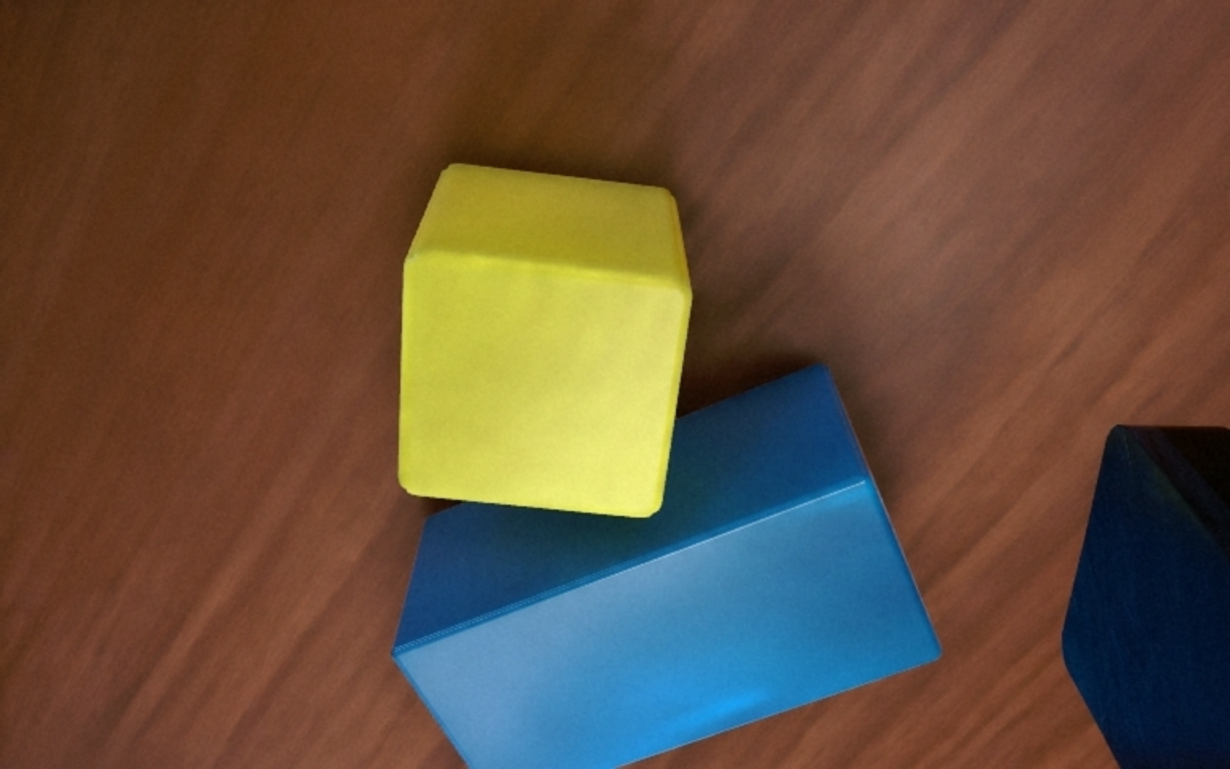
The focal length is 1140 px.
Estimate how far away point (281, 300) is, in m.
0.14
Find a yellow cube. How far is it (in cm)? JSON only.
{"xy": [551, 370], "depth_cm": 11.6}
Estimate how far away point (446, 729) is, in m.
0.14
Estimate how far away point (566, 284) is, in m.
0.11
